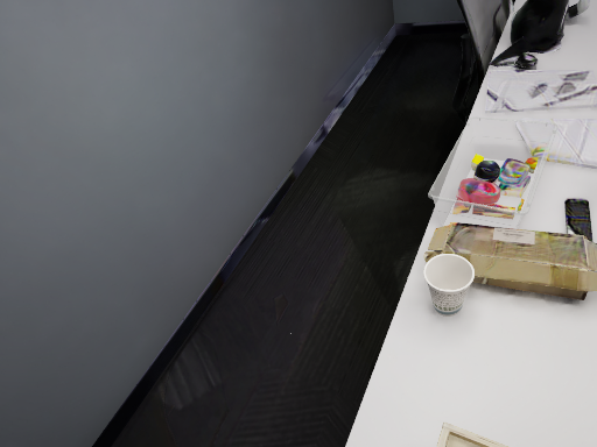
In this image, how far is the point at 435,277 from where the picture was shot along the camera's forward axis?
0.846 meters

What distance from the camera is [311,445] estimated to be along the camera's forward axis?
144.9 cm

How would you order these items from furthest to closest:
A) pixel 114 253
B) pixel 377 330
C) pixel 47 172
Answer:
pixel 377 330 → pixel 114 253 → pixel 47 172

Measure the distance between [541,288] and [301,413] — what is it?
3.336ft

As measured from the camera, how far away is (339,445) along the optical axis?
56.18 inches

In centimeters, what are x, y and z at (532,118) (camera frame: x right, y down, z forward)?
(66.4, -29.9, 120.9)

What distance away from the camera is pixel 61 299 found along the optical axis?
4.458 ft

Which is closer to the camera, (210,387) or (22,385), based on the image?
(22,385)

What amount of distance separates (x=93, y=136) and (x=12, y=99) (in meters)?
0.255

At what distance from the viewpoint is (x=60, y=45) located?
123.0 cm

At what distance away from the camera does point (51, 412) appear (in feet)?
4.572

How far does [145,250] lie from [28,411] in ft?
2.039

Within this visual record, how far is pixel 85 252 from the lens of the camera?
1407mm

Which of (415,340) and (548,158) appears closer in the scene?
(415,340)

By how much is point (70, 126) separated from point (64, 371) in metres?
0.801

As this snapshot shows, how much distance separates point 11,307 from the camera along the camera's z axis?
122.8 centimetres

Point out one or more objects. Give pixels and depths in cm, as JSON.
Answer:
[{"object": "paper cup", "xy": [440, 270], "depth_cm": 84.1}, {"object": "black bag", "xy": [539, 34], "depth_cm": 144.7}]

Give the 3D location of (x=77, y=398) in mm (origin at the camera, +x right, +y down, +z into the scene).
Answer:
(-762, 605, 1470)
